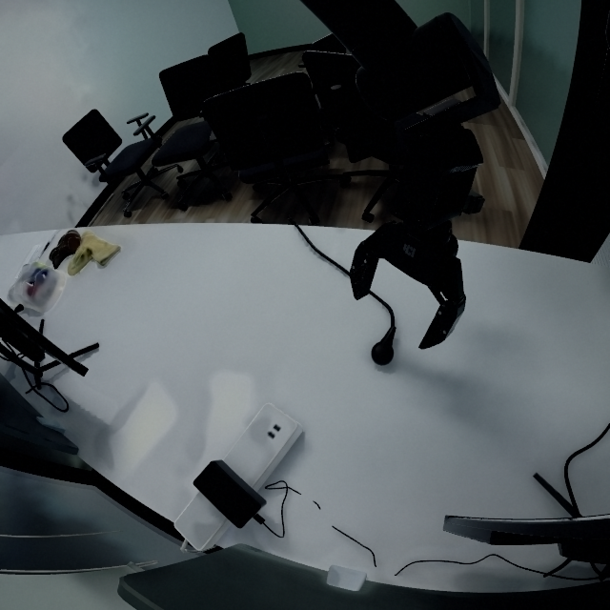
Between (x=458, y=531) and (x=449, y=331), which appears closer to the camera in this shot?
(x=458, y=531)

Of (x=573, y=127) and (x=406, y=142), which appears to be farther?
(x=573, y=127)

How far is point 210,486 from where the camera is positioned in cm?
34.2

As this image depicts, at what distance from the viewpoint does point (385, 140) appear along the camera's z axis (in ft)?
3.875

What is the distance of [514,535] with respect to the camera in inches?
4.97

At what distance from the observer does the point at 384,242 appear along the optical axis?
0.346 meters

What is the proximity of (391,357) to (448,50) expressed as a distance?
1.290 ft

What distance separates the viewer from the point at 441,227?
11.68 inches

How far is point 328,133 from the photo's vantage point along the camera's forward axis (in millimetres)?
1523

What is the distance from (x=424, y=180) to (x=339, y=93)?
1.099 meters

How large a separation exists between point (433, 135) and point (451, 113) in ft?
0.099

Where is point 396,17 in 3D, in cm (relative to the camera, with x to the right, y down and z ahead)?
(8.2, -25.7, 19.3)

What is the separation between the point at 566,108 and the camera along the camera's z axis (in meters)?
0.402

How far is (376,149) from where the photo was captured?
1.308 metres

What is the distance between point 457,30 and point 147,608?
1.639 feet

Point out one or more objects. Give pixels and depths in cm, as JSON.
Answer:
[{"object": "white power strip", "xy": [272, 427], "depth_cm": 41.4}, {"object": "black monitor", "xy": [29, 342], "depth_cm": 43.4}, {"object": "black power adapter", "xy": [244, 506], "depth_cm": 32.8}, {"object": "computer monitor", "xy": [518, 532], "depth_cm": 10.2}, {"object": "swivel chair", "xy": [254, 136], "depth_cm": 125.2}]

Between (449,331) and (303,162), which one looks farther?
(303,162)

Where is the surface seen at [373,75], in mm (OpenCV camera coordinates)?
(65, -220, 245)
